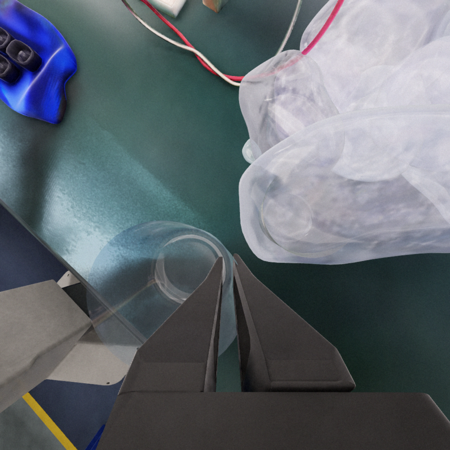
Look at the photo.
Where is the red cable at (338, 5) left-right relative to the gripper fingers, and how far?
[A] right: 10.1 cm
[B] left: 10.1 cm
Answer: [A]
The white cable at (217, 71): still ahead of the fingertips after they advance 40 cm in the direction they face?
[A] Yes
[B] No
Answer: [B]
How far sideways must you move the gripper to be aligned with the white cable at (217, 71) in centimetres?
Answer: Left: 1.3 cm.
Must the jaws be moved left so they line up with the translucent bag at (289, 212)?
[A] Yes
[B] No
Answer: [B]
Report the distance the translucent bag at (289, 212) lies ahead of the fingertips along the gripper's heading.
[A] 5.2 cm
[B] 7.9 cm
Answer: [A]
How far in front of the end effector tip, along its axis, is the red cable at (338, 5)?
[A] 13.8 cm
[B] 7.5 cm
Answer: [A]
